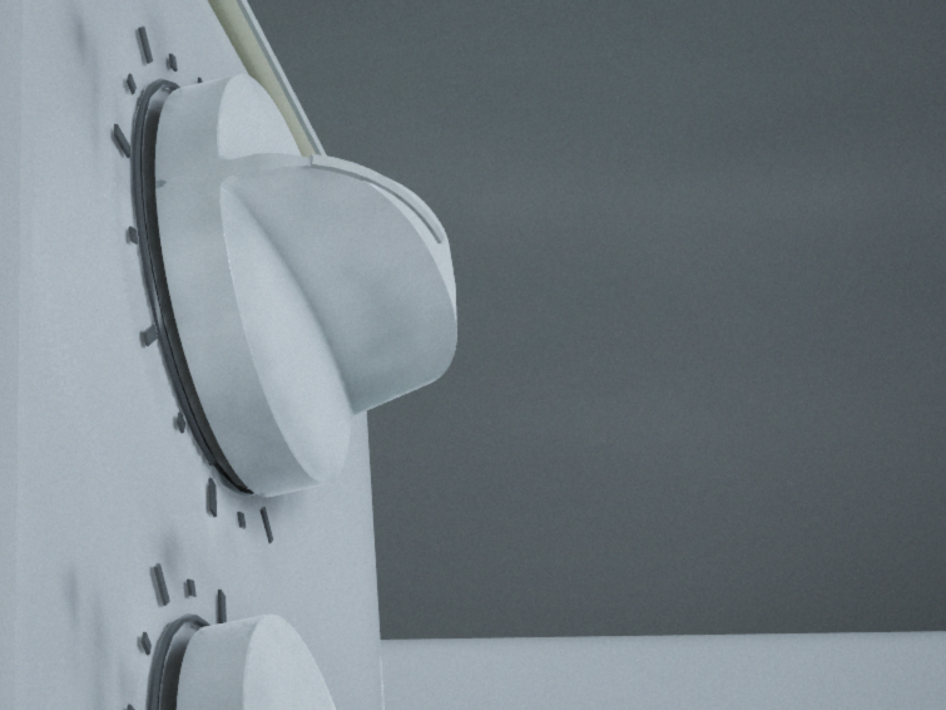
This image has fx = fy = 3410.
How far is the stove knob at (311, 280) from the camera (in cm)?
41.3
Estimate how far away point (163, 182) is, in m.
0.392
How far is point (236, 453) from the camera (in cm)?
39.4
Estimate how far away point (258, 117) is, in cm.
40.5
